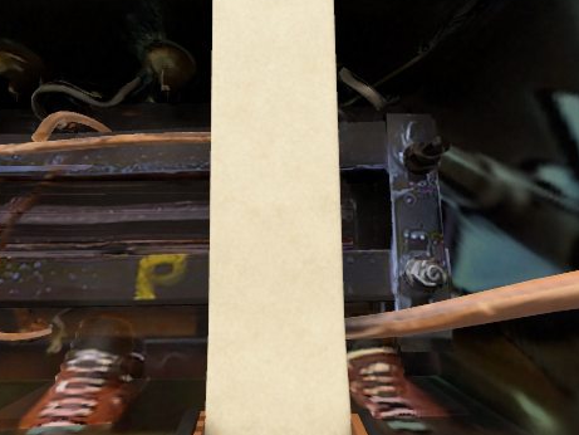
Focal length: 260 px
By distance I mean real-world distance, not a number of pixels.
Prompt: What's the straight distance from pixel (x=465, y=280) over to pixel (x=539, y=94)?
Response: 0.128 m

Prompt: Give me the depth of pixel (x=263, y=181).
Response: 0.093 m

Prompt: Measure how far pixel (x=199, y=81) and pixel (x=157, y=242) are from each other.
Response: 0.154 m

